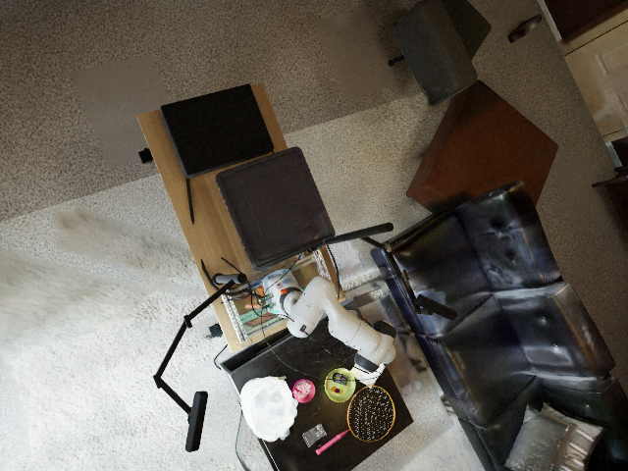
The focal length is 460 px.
Distance, the yellow-green bowl @ (x=342, y=397) to the spot at (x=136, y=307)?
A. 2.1 ft
B. 4.1 ft
Answer: B.
I'd like to know the distance between the spot at (x=438, y=221) and the spot at (x=404, y=163).
A. 3.7 ft
B. 1.8 ft
C. 1.3 ft
D. 2.6 ft
Answer: B.
Distance, the white container @ (x=259, y=409) to the storage tub lid @ (x=285, y=183)?
A. 2.0 ft
B. 1.1 ft
C. 0.6 ft
D. 3.7 ft
Answer: D.
What's the depth to the white container @ (x=259, y=409)?
A. 7.4 ft
B. 15.7 ft
Answer: A.
Is the storage tub lid @ (x=285, y=183) more distant from the camera than 9 ft?
A. No
B. Yes
Answer: A.
Give an estimate of the distance between the spot at (x=131, y=345) and the spot at (x=135, y=160).
A. 5.4 ft
B. 2.3 ft
C. 3.5 ft
Answer: C.
What's the spatial distance between the spot at (x=37, y=361) and the spot at (x=474, y=229)?
A. 2.9 ft
B. 5.0 ft
C. 8.6 ft
Answer: C.
